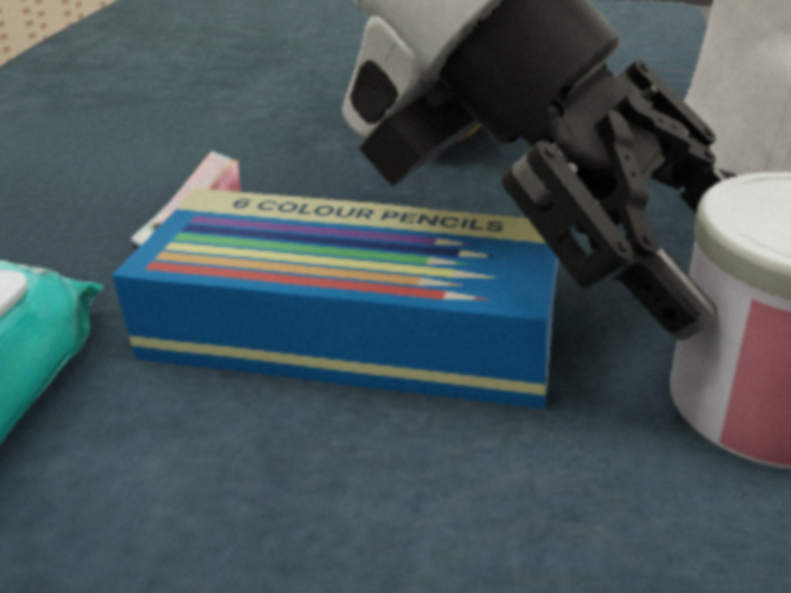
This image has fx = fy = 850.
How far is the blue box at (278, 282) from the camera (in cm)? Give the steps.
Actual size ≈ 21.0 cm
Endpoints: (122, 263), (551, 315)
Size in pixels = √((551 − 122)² + (315 − 263)²) = 432 px
Depth = focal length × actual size ÷ size in pixels = 850 × 21.0 ÷ 432 = 41.3 cm
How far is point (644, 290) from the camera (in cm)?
35.8
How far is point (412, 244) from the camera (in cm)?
44.0
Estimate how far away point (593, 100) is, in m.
0.392
